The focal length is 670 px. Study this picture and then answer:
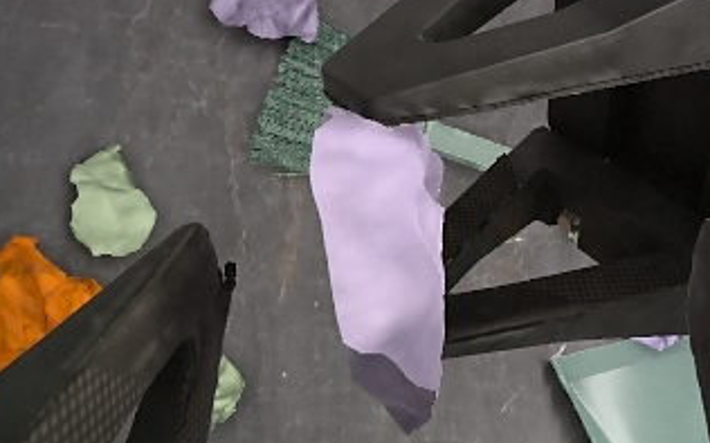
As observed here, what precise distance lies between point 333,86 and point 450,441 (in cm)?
35.7

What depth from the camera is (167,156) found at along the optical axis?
0.448 m

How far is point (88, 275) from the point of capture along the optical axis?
0.409 meters

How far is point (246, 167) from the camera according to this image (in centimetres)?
45.7

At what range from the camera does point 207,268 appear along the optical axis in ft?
0.320

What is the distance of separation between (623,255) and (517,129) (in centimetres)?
38.2

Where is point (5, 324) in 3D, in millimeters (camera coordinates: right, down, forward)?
(-174, 51, 369)

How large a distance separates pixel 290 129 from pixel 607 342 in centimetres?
26.9

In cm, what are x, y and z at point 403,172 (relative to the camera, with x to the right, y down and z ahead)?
(0.6, -0.6, 8.2)

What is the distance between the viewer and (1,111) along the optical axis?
17.25 inches

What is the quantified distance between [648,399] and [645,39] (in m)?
0.418

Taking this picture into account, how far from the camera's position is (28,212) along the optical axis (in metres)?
0.417

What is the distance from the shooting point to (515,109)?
20.71 inches

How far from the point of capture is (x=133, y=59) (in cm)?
47.2
